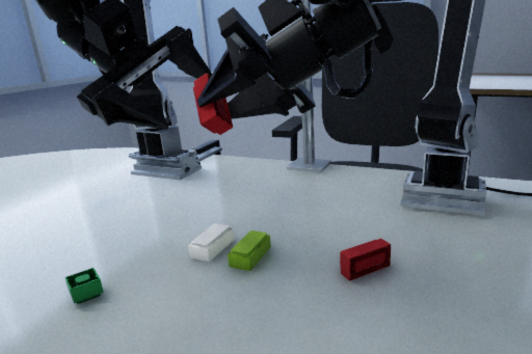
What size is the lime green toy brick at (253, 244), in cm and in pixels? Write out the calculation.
True size ~ 6.5 cm
Edge pixels: (234, 267), (264, 232)
Size in pixels = sqrt((264 - 234)**2 + (267 - 232)**2) = 46 px
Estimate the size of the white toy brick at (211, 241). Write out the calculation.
True size ~ 6.6 cm
Edge pixels: (193, 258), (228, 226)
Size in pixels = sqrt((228 - 193)**2 + (258 - 226)**2) = 47 px
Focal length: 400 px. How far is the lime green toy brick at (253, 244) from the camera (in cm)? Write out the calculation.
Distance = focal length * true size / size in pixels = 400 * 6.5 / 46 = 56.5 cm
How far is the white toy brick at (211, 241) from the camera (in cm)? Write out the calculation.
Distance = focal length * true size / size in pixels = 400 * 6.6 / 47 = 56.2 cm
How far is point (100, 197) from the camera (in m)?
0.76
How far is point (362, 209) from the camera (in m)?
0.68
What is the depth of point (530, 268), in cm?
49.7
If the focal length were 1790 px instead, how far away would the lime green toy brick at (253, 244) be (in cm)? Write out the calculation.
Distance = focal length * true size / size in pixels = 1790 * 6.5 / 46 = 252.9 cm
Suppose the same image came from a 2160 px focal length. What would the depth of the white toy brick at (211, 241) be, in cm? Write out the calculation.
Distance = focal length * true size / size in pixels = 2160 * 6.6 / 47 = 303.3 cm
